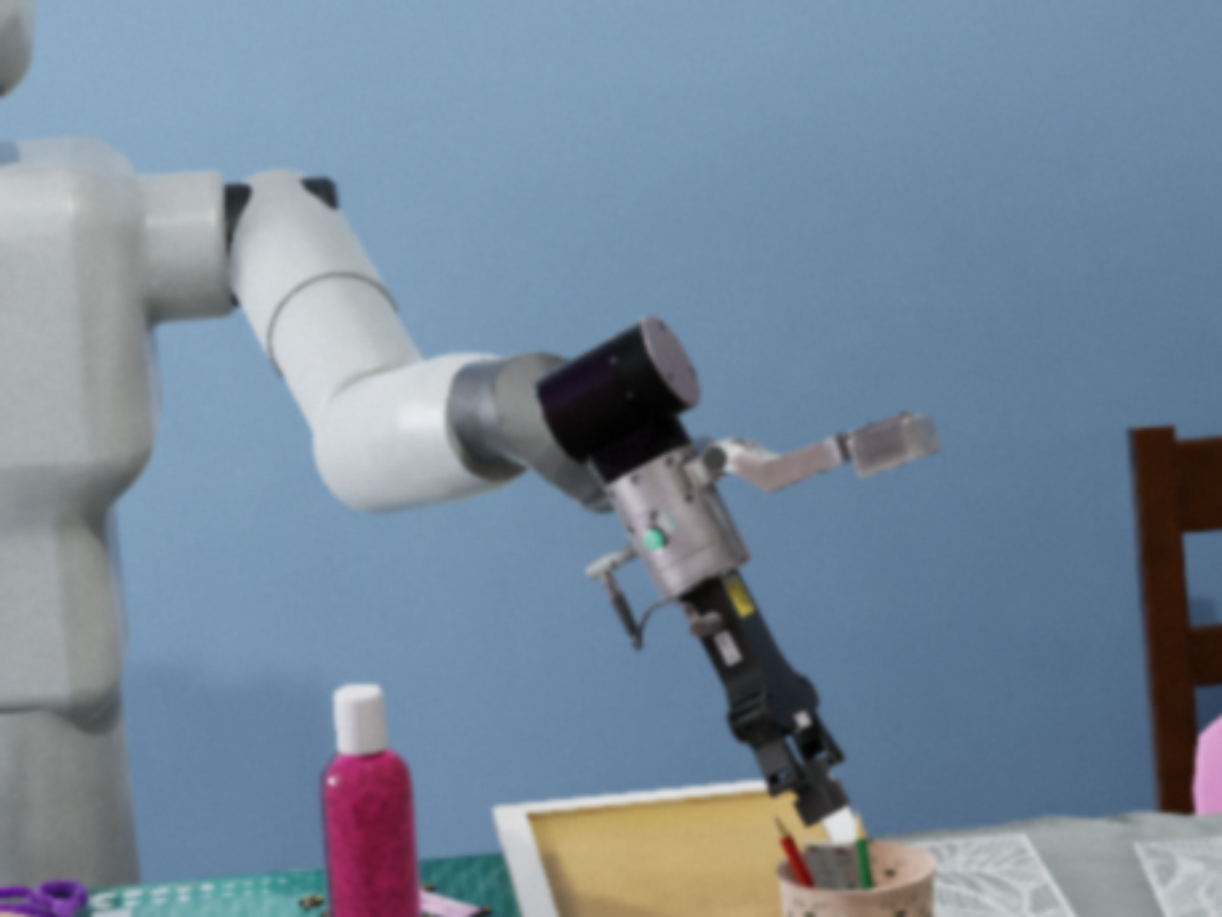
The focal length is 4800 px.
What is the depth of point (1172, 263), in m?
3.676
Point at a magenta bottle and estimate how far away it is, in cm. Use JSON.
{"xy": [356, 859], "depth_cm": 279.1}
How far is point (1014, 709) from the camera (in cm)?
376.8
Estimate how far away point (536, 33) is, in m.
3.599
